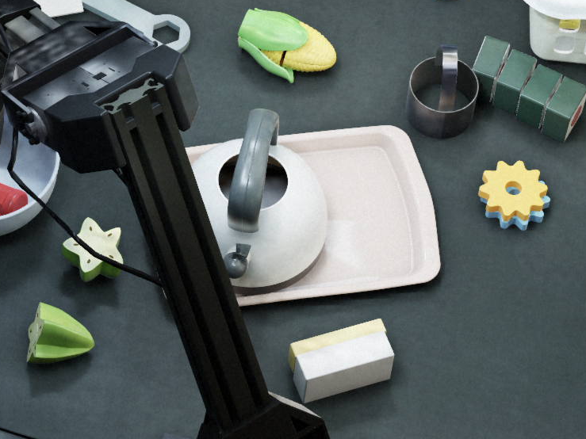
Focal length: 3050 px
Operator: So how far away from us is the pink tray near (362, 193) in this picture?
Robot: 2.41 m
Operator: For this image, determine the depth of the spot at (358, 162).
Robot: 2.43 m
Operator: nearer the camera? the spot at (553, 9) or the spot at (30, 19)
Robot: the spot at (30, 19)
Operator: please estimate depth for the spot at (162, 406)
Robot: 2.30 m
